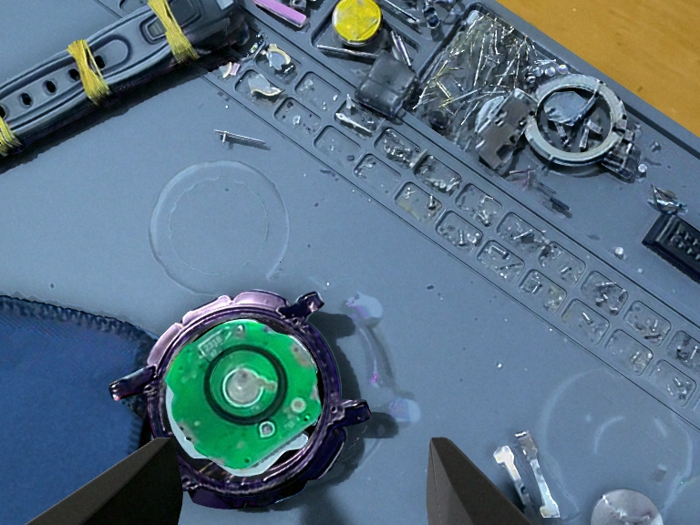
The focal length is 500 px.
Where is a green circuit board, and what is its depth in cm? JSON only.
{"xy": [239, 366], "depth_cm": 12.7}
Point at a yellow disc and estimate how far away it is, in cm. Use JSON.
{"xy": [356, 20], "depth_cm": 14.6}
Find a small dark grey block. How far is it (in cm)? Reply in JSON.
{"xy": [374, 93], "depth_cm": 14.5}
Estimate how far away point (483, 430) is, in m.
0.143
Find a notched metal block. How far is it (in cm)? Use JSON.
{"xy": [515, 113], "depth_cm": 14.6}
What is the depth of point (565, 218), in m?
0.150
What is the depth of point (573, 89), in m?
0.154
